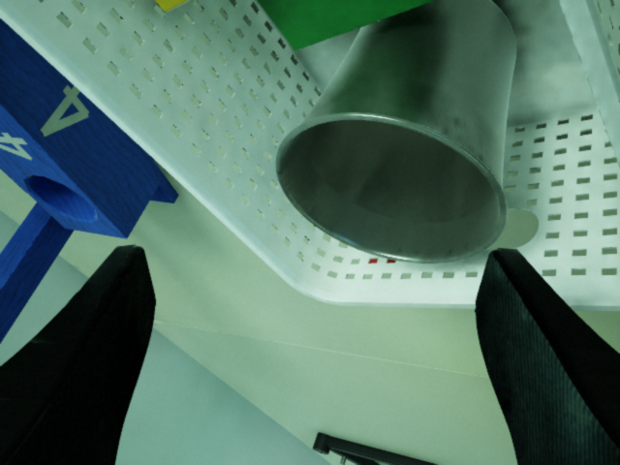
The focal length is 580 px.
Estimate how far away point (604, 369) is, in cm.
10.2
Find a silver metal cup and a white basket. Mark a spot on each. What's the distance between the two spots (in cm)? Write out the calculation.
Silver metal cup: pixel (405, 153), depth ≈ 23.9 cm
White basket: pixel (119, 104), depth ≈ 19.2 cm
Gap in the image plane ≈ 10.3 cm
Depth gap = 23.9 − 19.2 = 4.7 cm
Straight-line distance = √(gap in the image plane² + depth gap²) = √(10.3² + 4.7²) = 11.3 cm
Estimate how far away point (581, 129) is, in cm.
22.6
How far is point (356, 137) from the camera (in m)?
0.234
